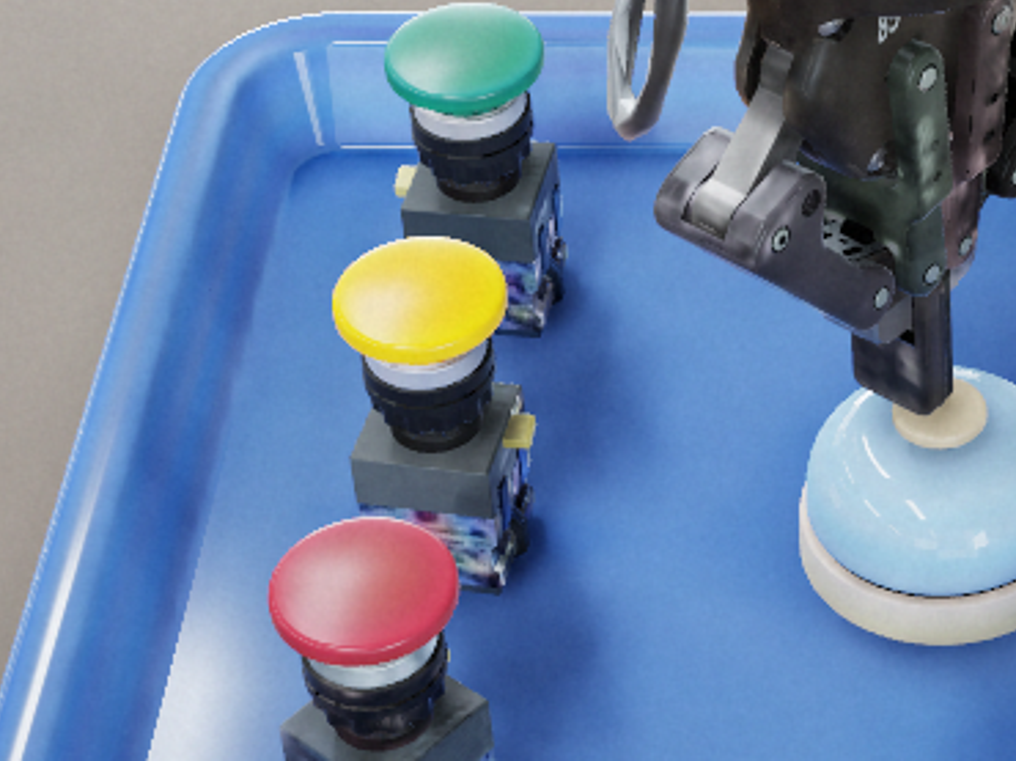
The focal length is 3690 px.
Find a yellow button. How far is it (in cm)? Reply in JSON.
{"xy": [462, 490], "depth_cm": 81.1}
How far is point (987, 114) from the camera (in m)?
0.761
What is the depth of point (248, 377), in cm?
89.2
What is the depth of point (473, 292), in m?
0.794
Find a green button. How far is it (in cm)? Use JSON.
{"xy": [459, 188], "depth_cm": 87.8}
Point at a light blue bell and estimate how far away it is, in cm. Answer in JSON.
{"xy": [929, 570], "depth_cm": 80.1}
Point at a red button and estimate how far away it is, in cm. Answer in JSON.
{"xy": [355, 633], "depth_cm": 71.7}
